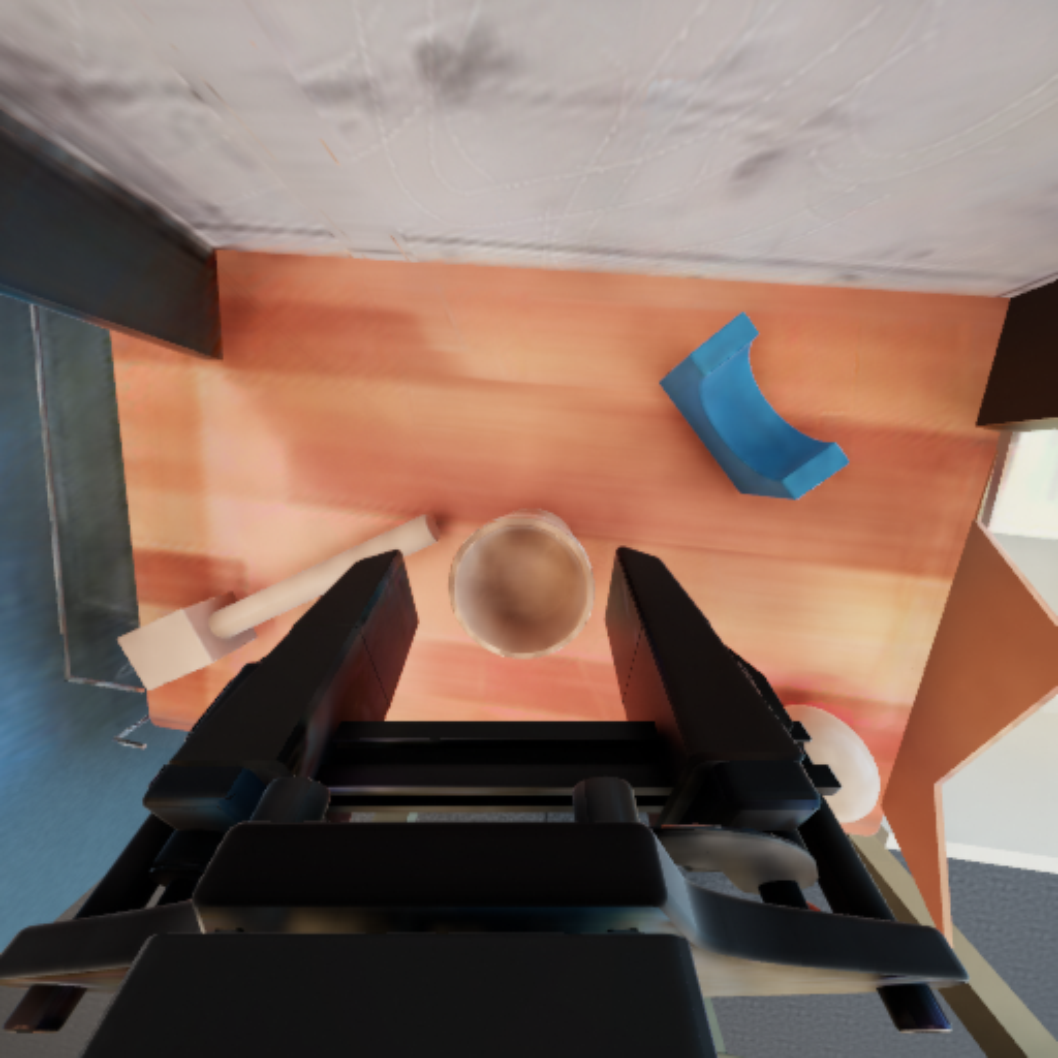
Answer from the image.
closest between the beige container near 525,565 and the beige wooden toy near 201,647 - The beige container.
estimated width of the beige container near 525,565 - 1.8 inches.
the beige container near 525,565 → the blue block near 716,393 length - 3.6 inches.
